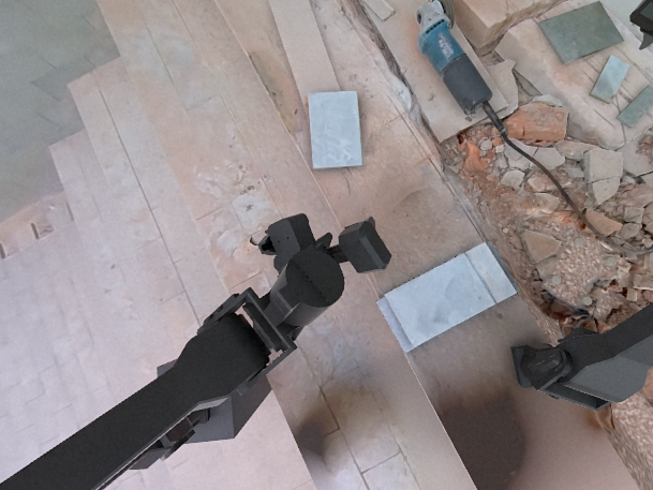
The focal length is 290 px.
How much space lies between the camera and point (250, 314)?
27.8cm

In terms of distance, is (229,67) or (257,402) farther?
(229,67)

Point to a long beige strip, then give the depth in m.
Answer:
(291, 15), 0.618 m

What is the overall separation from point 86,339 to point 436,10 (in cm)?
182.4

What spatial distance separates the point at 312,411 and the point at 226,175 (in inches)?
24.42

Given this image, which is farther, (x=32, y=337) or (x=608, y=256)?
(x=32, y=337)

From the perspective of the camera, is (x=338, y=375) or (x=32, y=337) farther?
(x=32, y=337)

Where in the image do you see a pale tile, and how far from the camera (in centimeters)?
(480, 271), 48.6 centimeters

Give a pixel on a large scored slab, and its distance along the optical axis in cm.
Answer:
(546, 68), 57.8 cm

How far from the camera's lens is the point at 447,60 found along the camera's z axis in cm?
56.8

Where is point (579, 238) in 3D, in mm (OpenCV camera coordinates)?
(501, -12, 553)

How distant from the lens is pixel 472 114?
603 millimetres

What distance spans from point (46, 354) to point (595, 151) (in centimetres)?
215.3

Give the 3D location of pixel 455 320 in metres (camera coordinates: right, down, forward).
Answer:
(0.219, 0.128, 0.478)

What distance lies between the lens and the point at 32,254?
146.3 cm

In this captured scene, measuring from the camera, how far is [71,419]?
4.354 ft

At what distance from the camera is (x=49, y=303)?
141.6cm

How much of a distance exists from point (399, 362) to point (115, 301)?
109.9 cm

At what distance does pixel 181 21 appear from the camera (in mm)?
842

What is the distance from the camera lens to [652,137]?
1.913 feet

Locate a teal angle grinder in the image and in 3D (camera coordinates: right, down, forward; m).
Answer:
(457, 61), at (0.259, -0.361, 0.559)
